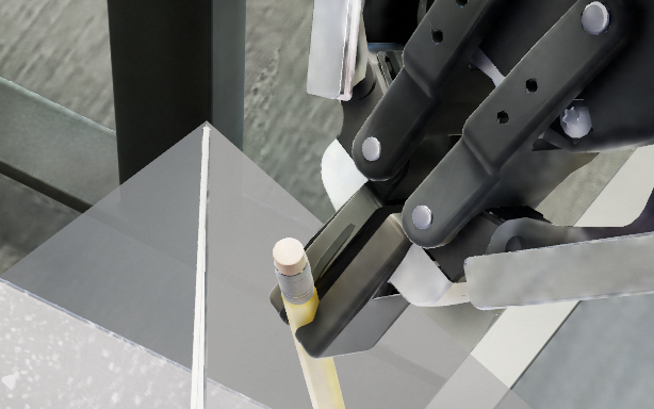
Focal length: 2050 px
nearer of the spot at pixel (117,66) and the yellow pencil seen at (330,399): yellow pencil seen at (330,399)
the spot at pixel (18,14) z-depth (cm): 179.5
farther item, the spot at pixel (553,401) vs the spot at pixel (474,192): spot at pixel (553,401)
